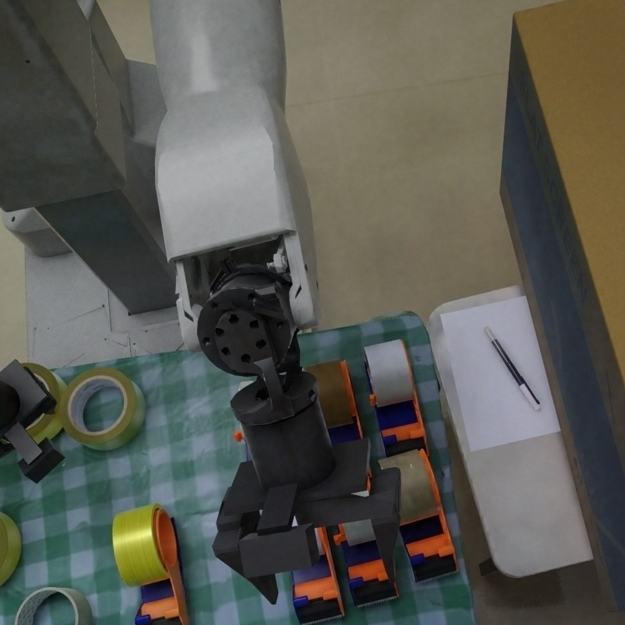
how far apart the point at (75, 313) and the tape dispenser seen at (434, 538)
Give it in millimetres.
Around 772 millimeters, point to point.

Depth estimate for the white slab seen at (534, 478), please. Give it in millimetres.
That's 1022 millimeters.

distance camera the yellow tape roll seen at (135, 533)
Give it in millimetres.
I'd say 934 millimeters.

Give an estimate of the distance between the yellow tape roll seen at (135, 533) and the point at (598, 569). Give it in millimetres.
577 millimeters

How far away from the viewer does the point at (75, 313) sit? Give it in millimetres.
It's about 1385 millimeters away.

